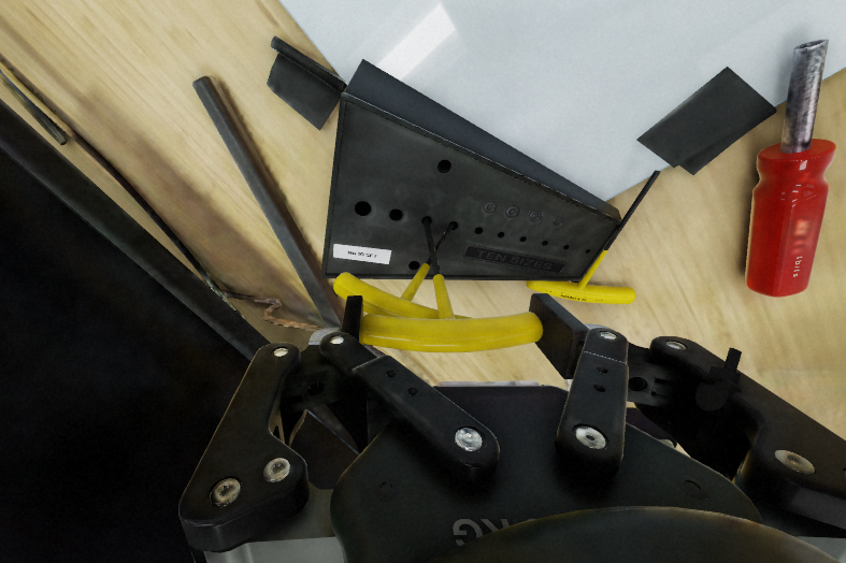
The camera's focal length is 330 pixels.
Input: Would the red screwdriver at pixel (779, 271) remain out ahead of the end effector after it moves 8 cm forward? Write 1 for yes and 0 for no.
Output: 0
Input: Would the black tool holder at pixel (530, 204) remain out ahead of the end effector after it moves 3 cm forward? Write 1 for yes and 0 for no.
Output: 1
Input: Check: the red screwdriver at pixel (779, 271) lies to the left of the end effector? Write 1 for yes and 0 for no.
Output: 0
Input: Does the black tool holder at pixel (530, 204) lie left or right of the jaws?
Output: Hmm, right.
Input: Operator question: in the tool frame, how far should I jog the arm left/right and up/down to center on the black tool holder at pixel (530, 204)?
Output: Shift 6.7 cm to the right and 3.9 cm up.
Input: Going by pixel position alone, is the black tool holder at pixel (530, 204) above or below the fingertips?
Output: The black tool holder at pixel (530, 204) appears above the fingertips in the picture.
